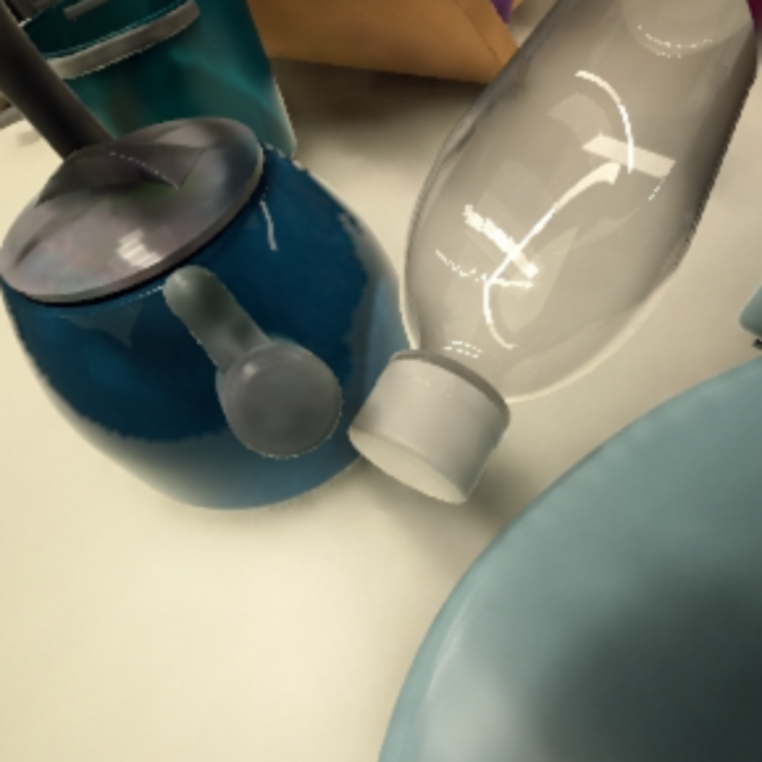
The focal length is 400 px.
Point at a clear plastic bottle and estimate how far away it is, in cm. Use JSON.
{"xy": [629, 164], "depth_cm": 8.0}
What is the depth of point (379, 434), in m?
0.079
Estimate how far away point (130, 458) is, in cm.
10.9
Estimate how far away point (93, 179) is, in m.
0.096
